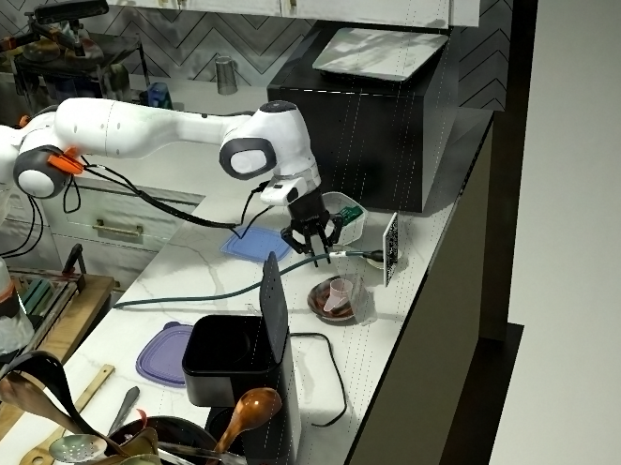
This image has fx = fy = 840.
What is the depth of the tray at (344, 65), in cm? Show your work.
True size: about 25.9 cm
Opposite edges: (320, 53), (427, 61)
Size in the image = sqrt((427 - 320)^2 + (61 - 53)^2) = 107 px
Distance from the camera = focal length * true size / size in the image = 840 * 25.9 / 107 = 203.3 cm
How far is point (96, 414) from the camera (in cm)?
162.2
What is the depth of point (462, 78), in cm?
246.4
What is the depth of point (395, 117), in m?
1.915
